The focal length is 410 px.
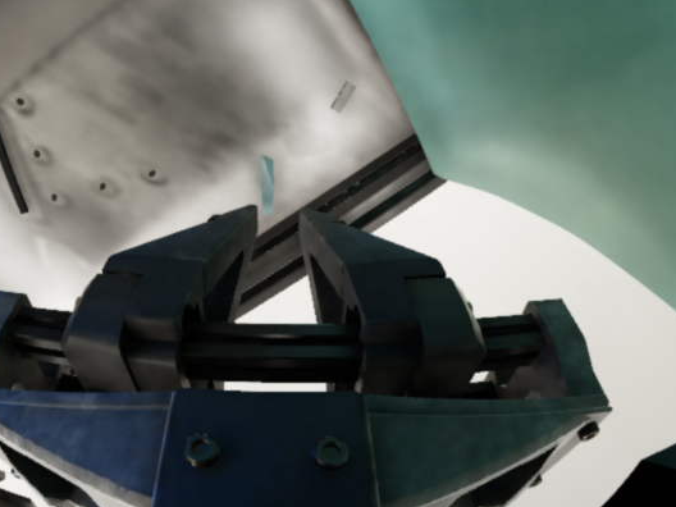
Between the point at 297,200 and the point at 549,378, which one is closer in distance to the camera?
the point at 549,378

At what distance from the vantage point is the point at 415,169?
173 millimetres

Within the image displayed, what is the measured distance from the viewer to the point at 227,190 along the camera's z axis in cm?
16.6

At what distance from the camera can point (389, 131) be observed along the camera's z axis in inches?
7.12

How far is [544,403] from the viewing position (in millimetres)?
72

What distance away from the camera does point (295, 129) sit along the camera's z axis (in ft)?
0.531

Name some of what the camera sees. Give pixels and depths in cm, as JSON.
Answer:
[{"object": "thin black strip", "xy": [18, 196], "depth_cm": 12.5}]

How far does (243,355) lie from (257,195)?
103mm

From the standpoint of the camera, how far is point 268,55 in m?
0.138

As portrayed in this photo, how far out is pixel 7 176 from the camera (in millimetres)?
118

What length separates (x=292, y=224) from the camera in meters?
0.182

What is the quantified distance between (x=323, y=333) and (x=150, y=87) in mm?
105

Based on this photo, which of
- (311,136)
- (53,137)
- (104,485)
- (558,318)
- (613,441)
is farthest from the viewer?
(613,441)

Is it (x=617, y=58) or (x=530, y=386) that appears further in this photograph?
(x=530, y=386)

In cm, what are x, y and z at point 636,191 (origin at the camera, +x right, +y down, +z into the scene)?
(8.1, -1.4, 9.1)

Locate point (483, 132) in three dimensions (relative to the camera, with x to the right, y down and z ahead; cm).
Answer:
(5.1, -4.0, 13.2)

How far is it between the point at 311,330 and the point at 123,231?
0.111m

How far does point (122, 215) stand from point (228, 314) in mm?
69
